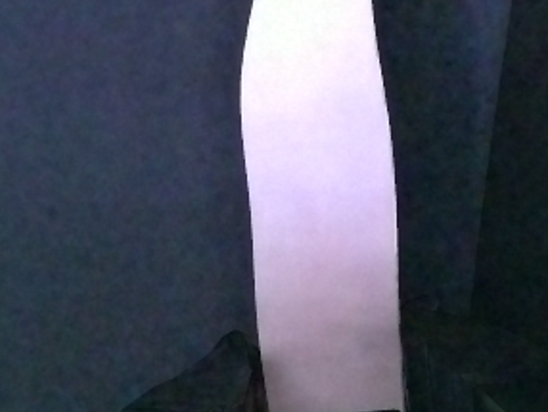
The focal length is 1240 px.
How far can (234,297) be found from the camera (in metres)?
0.175

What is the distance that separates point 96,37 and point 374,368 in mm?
54

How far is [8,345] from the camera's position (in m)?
0.177

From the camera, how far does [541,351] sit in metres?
0.126

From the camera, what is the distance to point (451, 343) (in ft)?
0.433

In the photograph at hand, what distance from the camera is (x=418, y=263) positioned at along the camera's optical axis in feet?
0.572

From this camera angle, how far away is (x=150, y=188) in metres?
0.166

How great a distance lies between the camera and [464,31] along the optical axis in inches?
6.21

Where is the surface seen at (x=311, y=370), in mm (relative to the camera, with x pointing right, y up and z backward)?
(4, -19, -143)

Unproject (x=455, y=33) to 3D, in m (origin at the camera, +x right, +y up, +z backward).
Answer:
(0.023, 0.022, -0.158)

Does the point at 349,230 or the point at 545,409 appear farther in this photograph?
the point at 349,230

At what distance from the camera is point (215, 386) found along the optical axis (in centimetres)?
12.7

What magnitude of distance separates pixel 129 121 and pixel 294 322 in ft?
0.126

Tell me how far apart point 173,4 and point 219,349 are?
4.4 cm

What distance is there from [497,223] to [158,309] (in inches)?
1.93

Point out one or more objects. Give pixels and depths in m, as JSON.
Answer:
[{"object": "knife", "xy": [297, 12], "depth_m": 0.125}]
